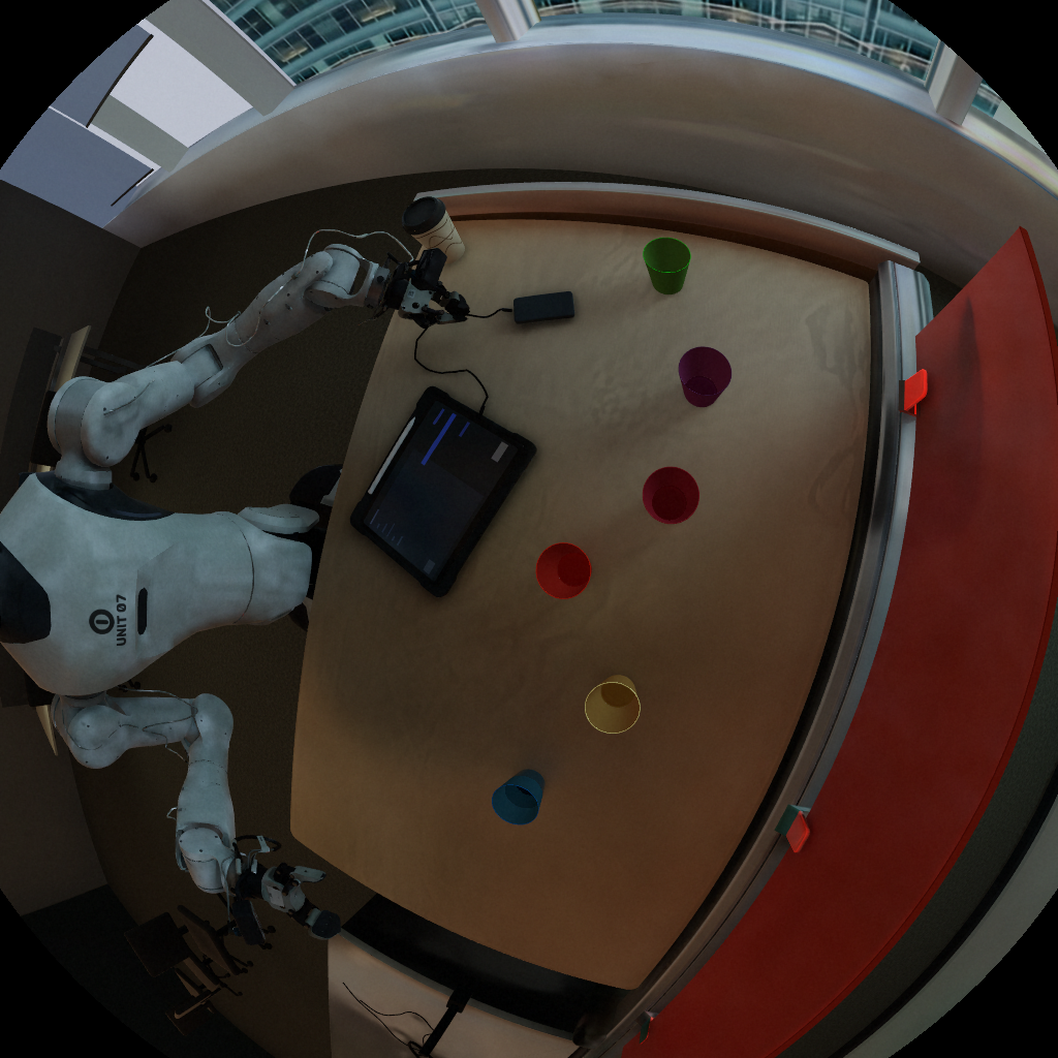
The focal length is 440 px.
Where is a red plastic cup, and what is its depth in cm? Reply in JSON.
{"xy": [560, 579], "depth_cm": 69.6}
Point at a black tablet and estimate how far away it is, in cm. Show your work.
Position in the image: (425, 504)
Endpoints: (393, 559), (484, 416)
Size in the image = sqrt((484 - 393)^2 + (559 - 416)^2) = 169 px
Physical size ≈ 30.3 cm
Depth = focal length * physical size / size in the image = 440 * 30.3 / 169 = 78.9 cm
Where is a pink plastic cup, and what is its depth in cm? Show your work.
Position in the image: (672, 496)
Endpoints: (642, 495), (699, 495)
Size in the image = 699 - 642 = 57 px
Physical size ≈ 8.1 cm
Depth = focal length * physical size / size in the image = 440 * 8.1 / 57 = 62.5 cm
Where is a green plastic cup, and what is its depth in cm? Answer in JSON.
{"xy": [670, 260], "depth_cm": 64.9}
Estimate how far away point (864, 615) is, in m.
0.509
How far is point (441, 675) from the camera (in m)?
0.747
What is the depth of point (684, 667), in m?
0.631
